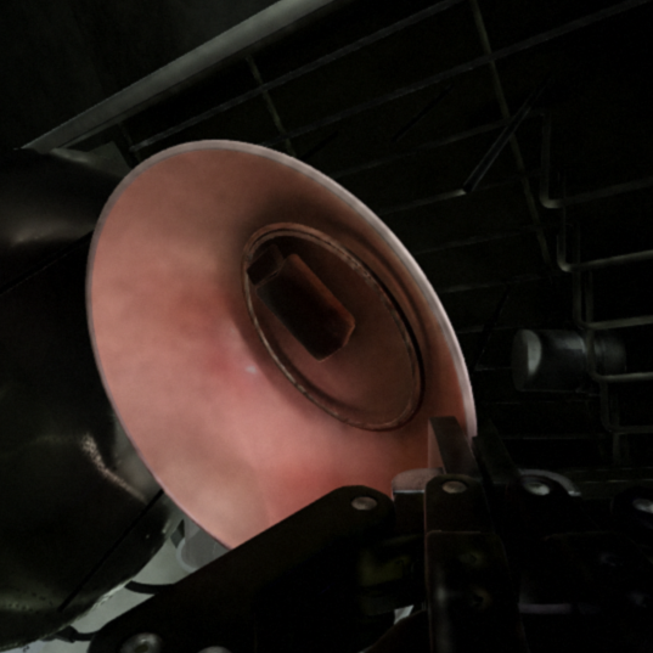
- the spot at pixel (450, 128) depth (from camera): 11.6 inches.
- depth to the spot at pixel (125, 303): 8.8 inches.
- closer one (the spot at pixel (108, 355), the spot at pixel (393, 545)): The spot at pixel (393, 545).
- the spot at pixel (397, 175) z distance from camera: 12.7 inches.
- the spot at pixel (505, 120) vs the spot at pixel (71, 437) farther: The spot at pixel (71, 437).
